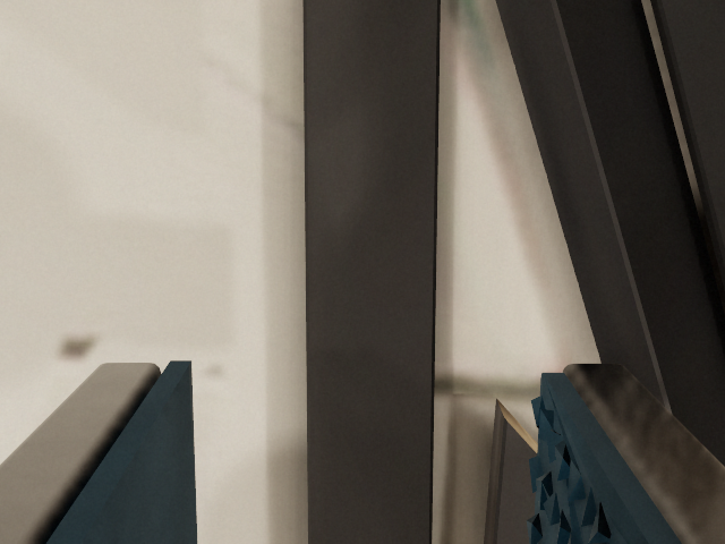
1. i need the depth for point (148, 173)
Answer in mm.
154 mm.
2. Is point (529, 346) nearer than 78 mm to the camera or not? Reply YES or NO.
NO.
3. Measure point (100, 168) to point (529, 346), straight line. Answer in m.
0.073 m.
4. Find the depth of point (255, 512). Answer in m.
0.165 m.
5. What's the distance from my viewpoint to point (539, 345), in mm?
159 mm.
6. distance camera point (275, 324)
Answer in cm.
15.9 cm.
